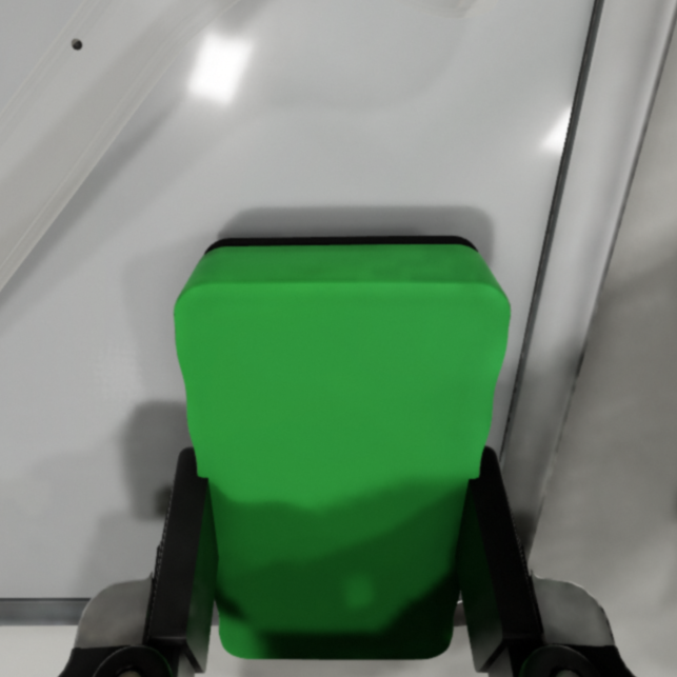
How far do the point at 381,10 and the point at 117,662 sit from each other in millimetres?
113

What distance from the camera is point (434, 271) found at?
9.5 cm

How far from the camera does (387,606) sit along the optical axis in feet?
0.435

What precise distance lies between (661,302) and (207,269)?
0.363 feet

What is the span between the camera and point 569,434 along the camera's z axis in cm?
16.4

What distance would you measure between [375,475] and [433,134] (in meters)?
0.066

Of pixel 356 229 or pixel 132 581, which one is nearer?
pixel 132 581

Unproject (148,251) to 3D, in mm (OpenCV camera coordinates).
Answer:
(-40, -18, 120)

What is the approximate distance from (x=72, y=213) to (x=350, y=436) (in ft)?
0.233

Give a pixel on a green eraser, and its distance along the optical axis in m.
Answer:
(279, 359), 0.097 m

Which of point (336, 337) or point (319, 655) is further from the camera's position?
point (319, 655)

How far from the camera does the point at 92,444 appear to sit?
0.146 m

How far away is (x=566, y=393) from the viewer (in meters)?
0.138

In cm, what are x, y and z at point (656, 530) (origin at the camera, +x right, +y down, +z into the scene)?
(9.9, 6.0, 18.5)

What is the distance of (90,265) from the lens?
121mm

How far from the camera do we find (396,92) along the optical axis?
107 mm

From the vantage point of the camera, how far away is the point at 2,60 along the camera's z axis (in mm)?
101

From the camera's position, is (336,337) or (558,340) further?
(558,340)
